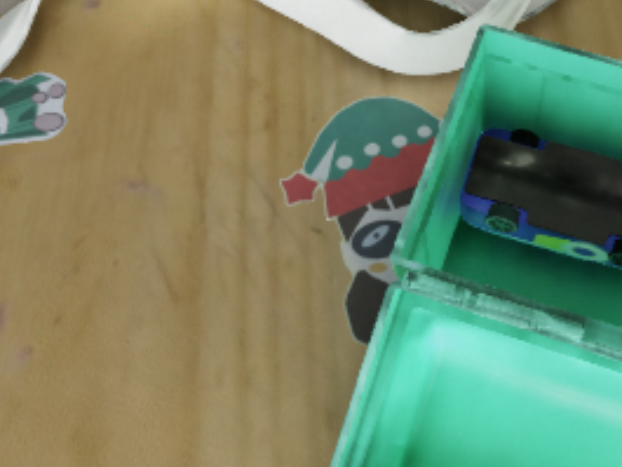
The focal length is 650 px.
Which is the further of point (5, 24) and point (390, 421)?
point (5, 24)

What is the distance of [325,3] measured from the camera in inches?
9.49

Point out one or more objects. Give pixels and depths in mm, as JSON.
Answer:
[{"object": "toy car", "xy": [559, 181], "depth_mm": 189}]

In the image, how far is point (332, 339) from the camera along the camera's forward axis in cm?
20.6

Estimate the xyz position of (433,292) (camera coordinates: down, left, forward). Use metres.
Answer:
(0.013, -0.027, 0.141)

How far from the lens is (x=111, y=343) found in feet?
0.705

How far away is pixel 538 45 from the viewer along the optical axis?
169mm

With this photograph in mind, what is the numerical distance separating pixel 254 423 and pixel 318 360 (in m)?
0.024

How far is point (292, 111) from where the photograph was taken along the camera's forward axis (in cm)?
24.2

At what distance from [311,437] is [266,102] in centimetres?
11.8

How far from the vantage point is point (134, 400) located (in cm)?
20.7

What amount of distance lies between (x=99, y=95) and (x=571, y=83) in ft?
0.557

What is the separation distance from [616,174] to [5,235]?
196 millimetres

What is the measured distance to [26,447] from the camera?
0.676ft

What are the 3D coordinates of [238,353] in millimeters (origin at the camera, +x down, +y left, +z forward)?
(35, 20, 208)

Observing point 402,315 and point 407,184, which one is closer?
point 402,315

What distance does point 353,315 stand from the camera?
20.7 cm

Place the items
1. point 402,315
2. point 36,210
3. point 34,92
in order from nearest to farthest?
point 402,315 < point 36,210 < point 34,92
